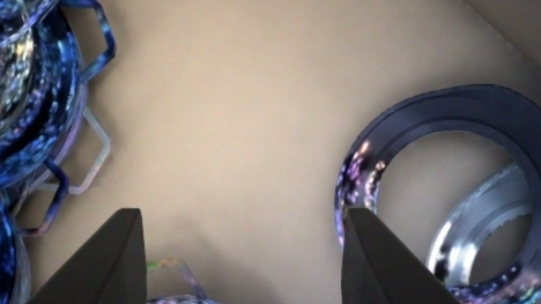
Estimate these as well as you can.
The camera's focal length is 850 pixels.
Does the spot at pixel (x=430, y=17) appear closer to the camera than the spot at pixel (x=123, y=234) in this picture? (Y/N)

N

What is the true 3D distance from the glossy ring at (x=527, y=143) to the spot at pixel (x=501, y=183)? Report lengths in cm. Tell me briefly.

Straight line: 1.4 centimetres.

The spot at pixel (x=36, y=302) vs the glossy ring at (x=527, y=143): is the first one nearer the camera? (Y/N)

Y

